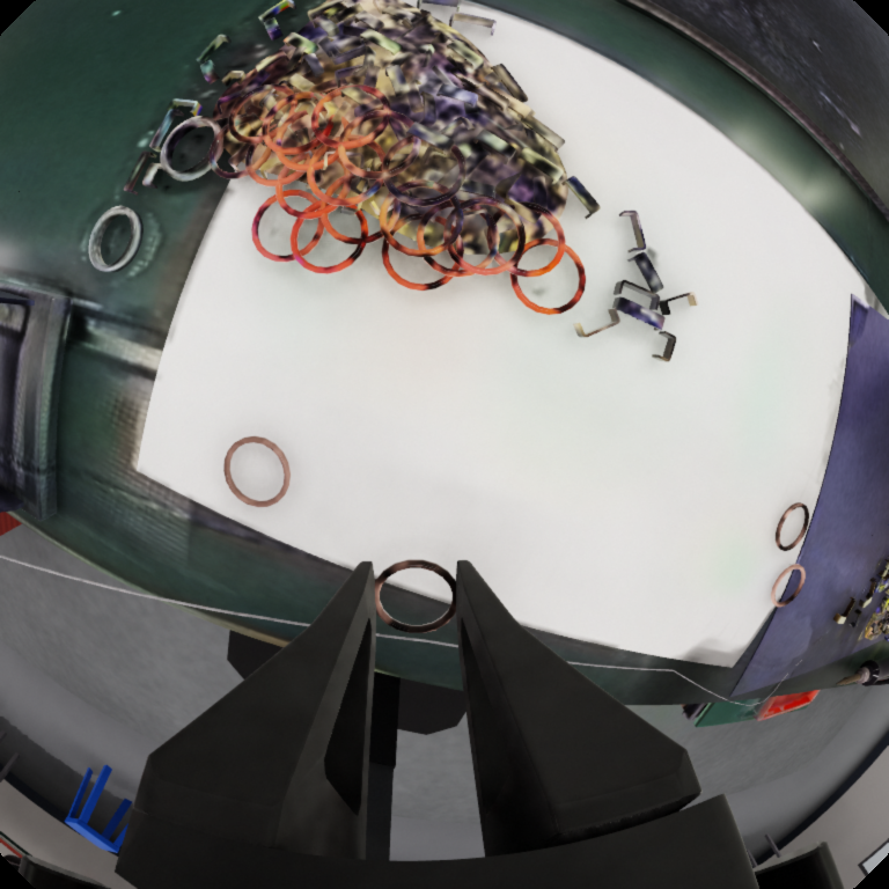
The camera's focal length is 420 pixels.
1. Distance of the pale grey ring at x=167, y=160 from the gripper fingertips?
6 inches
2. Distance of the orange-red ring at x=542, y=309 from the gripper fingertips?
3 inches
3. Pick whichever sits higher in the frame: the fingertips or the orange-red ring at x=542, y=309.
the orange-red ring at x=542, y=309
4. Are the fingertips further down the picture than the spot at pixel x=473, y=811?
no
